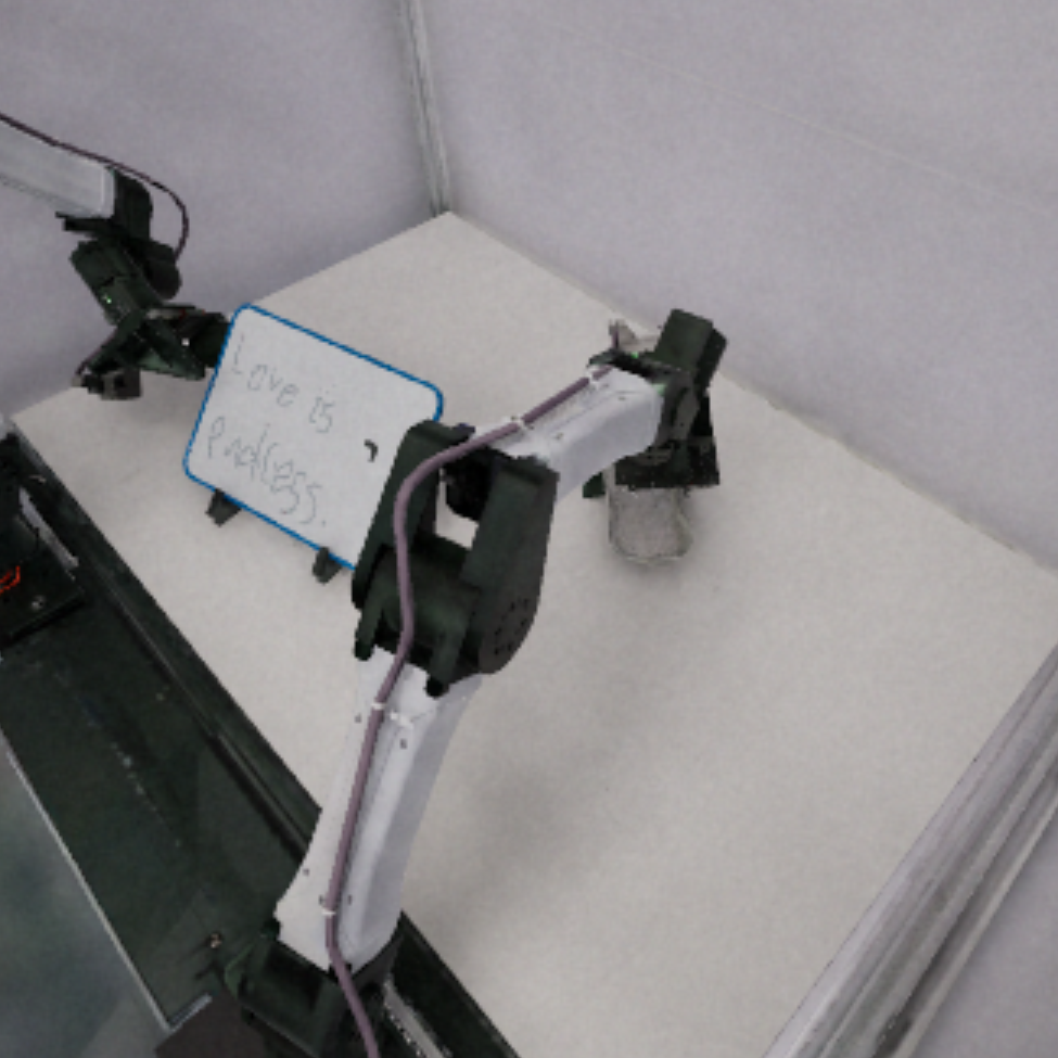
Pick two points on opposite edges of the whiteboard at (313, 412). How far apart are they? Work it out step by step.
True span ≈ 21.5 cm
Edges: (260, 518), (347, 345)
Span in the image = √((347 - 260)² + (518 - 345)²) = 194 px
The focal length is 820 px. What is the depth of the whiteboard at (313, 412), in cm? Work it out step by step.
Depth = focal length · true span / span in the image = 820 · 21.5 / 194 = 90.9 cm
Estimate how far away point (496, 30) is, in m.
1.10
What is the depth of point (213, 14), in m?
1.02
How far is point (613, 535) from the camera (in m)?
0.90
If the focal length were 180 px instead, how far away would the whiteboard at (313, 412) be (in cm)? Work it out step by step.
Depth = focal length · true span / span in the image = 180 · 21.5 / 194 = 19.9 cm
